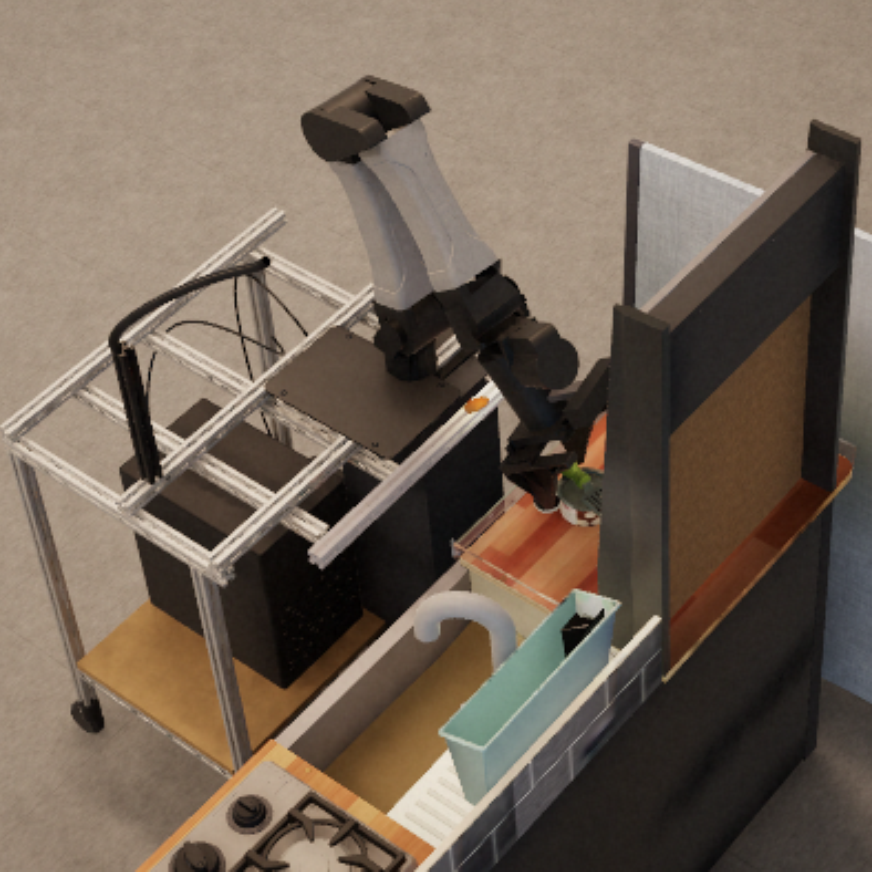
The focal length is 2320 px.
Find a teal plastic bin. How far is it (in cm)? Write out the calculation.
Position in the image: (492, 755)
Edge pixels: (456, 769), (614, 600)
Apparent span = √((614 − 456)² + (769 − 600)²) = 231 px
Actual span ≈ 23.5 cm
Distance = focal length × actual span ÷ apparent span = 2320 × 23.5 ÷ 231 = 236.0 cm
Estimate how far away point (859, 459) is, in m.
2.864
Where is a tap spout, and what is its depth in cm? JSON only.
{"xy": [441, 611], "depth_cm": 230.8}
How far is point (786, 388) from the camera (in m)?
2.554
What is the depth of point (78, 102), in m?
4.189
